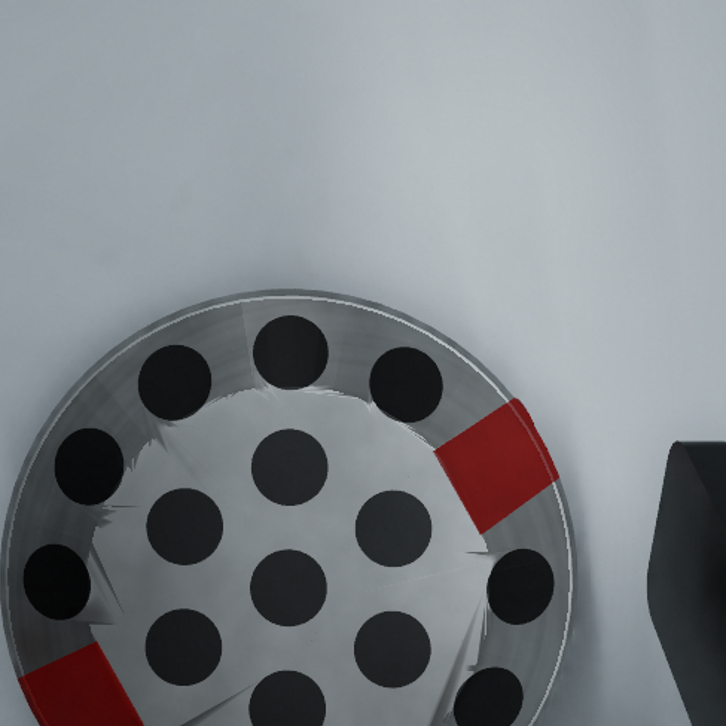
how far away is the grille @ (244, 594) from the camera in this shot
[millimeters]
Answer: about 131 millimeters
I'd like the distance from the camera to the spot at pixel (326, 592). [millimeters]
Answer: about 132 millimeters
Which is the closer of the two, the spot at pixel (464, 441) or the spot at pixel (268, 64)?
Answer: the spot at pixel (464, 441)
What's the distance from my viewpoint to the spot at pixel (142, 137) in millimeters?
Answer: about 166 millimeters
